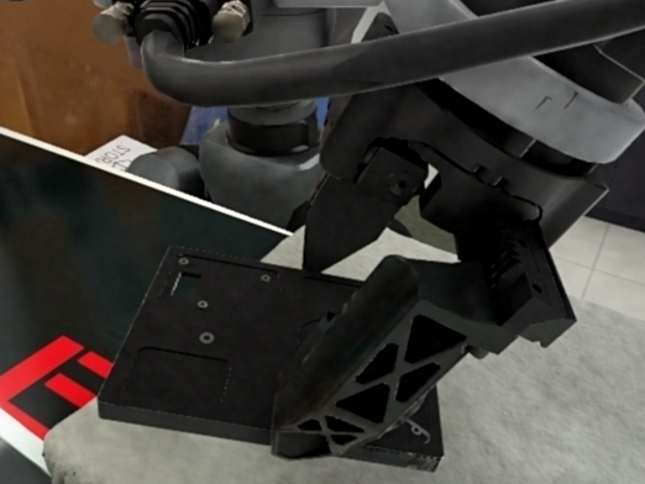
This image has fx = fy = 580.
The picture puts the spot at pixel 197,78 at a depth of 7.2 centimetres.
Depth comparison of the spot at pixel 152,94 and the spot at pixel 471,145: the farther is the spot at pixel 152,94.
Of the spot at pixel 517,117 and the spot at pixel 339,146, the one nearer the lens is the spot at pixel 517,117.
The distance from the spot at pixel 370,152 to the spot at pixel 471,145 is 2.1 centimetres.
